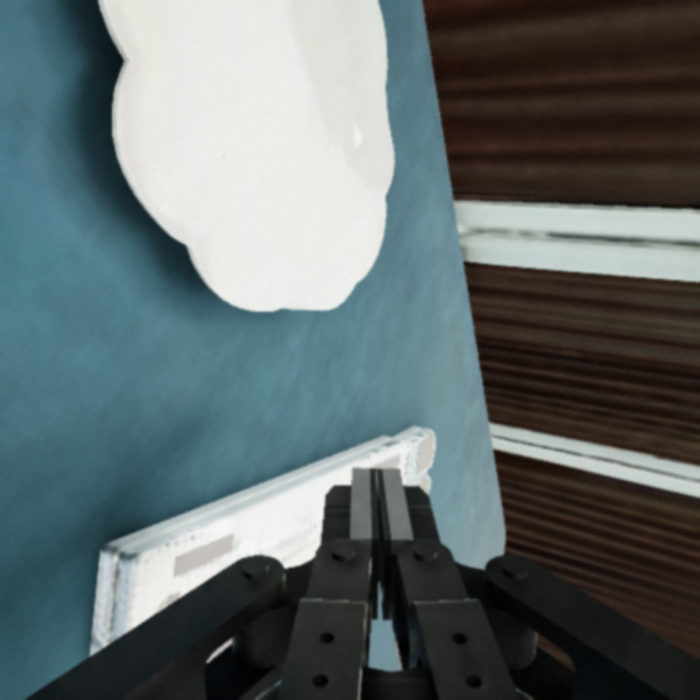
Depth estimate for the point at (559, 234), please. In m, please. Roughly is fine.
0.46 metres
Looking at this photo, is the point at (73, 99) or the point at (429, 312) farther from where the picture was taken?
The point at (429, 312)
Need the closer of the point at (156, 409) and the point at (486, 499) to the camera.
The point at (156, 409)
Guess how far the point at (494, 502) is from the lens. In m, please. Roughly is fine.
0.72 metres
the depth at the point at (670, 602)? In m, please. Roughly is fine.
0.87 metres
